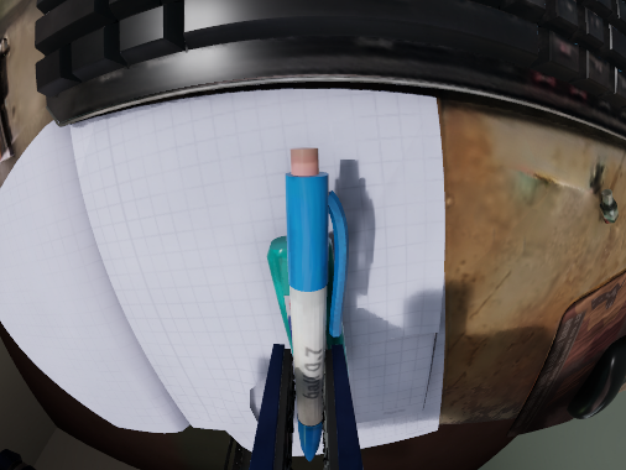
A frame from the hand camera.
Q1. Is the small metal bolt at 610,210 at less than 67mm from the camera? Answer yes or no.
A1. no

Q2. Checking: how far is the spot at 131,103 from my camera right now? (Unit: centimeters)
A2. 8.0cm

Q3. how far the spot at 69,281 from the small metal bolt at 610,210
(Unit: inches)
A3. 11.4in

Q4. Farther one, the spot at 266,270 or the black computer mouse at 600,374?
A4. the black computer mouse at 600,374

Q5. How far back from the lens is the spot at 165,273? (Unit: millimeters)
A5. 111mm

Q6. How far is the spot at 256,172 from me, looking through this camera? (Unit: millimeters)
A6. 97mm

